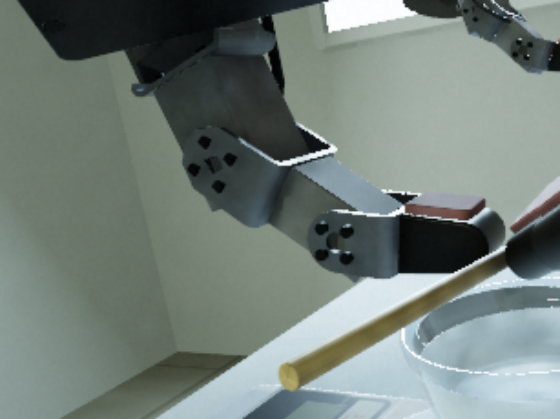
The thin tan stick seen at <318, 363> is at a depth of 0.13m.
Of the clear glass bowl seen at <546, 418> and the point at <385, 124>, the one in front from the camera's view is the clear glass bowl seen at <546, 418>.
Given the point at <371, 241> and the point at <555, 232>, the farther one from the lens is the point at <371, 241>.
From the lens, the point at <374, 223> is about 0.20m away.
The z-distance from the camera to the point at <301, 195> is 0.21m.
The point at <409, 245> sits 0.20m from the camera.
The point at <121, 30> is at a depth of 0.20m.
